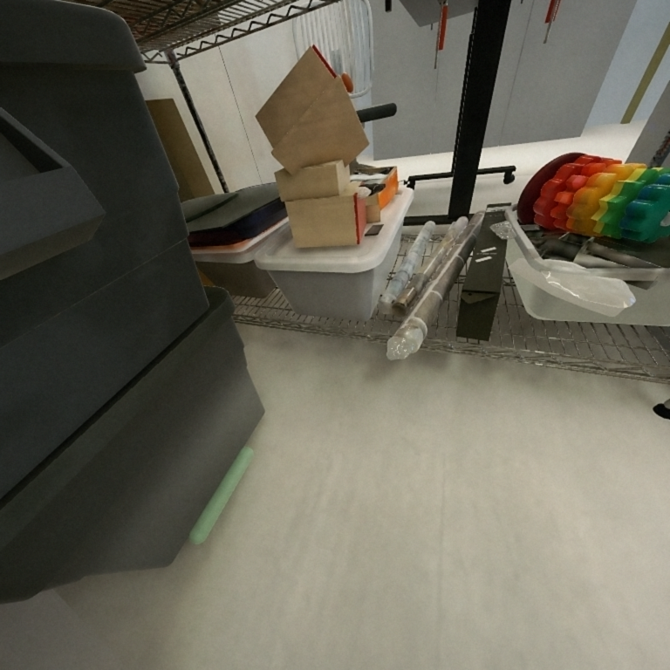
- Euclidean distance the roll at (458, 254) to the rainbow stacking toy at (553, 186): 207 mm
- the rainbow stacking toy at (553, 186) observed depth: 499 mm
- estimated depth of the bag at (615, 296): 349 mm
